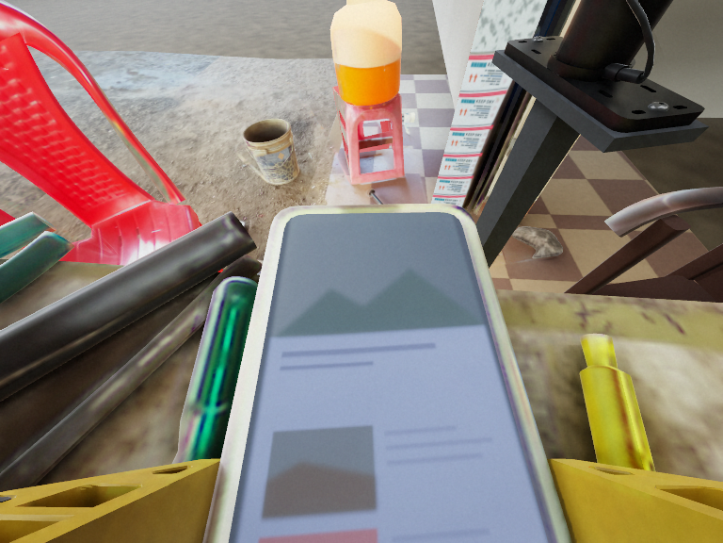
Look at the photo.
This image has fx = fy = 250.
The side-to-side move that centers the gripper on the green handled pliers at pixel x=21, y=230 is 21.1 cm left.
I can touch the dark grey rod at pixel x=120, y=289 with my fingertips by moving 11.2 cm left, 4.8 cm up and 4.3 cm forward.
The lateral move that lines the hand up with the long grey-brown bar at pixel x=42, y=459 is 12.0 cm left.
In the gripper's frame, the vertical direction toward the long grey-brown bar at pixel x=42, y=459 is down.
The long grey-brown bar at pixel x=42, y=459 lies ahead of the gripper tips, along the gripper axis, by 2.7 cm.
